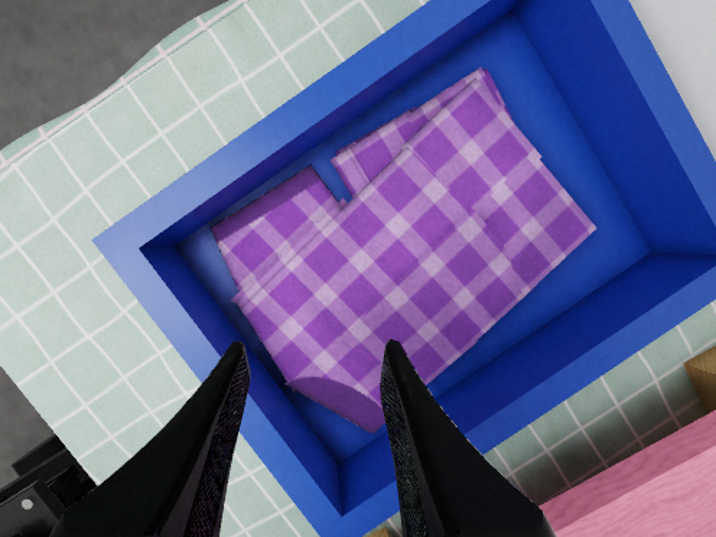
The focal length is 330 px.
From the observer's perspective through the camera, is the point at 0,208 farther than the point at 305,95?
Yes

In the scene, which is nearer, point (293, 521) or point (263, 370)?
point (263, 370)

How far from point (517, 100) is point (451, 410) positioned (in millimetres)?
264

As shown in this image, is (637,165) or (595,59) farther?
(637,165)

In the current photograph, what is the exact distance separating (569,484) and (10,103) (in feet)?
4.92

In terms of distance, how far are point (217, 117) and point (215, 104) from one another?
1.0 centimetres

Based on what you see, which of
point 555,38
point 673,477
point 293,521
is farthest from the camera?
point 293,521

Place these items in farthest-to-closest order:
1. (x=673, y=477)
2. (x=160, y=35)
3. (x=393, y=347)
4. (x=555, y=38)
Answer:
(x=160, y=35) → (x=555, y=38) → (x=673, y=477) → (x=393, y=347)

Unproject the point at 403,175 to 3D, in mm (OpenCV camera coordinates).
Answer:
(33, -74, 263)

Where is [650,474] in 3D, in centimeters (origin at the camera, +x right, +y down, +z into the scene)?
(19.4, 13.8, 24.2)

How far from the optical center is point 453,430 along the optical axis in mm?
94

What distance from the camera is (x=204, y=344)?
21.7 centimetres

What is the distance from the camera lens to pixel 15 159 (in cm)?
24.0

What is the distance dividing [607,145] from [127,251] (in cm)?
37.5

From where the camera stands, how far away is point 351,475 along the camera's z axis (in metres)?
0.28

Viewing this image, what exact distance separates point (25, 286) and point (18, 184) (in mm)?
85

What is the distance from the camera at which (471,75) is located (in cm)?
26.8

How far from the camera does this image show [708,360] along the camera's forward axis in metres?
0.33

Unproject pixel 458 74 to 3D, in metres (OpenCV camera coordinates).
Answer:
(0.080, -0.161, 0.279)

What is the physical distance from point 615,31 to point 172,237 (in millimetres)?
338

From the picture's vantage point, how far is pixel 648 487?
0.24m

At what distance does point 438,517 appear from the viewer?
72 millimetres

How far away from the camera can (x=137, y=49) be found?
0.90 m
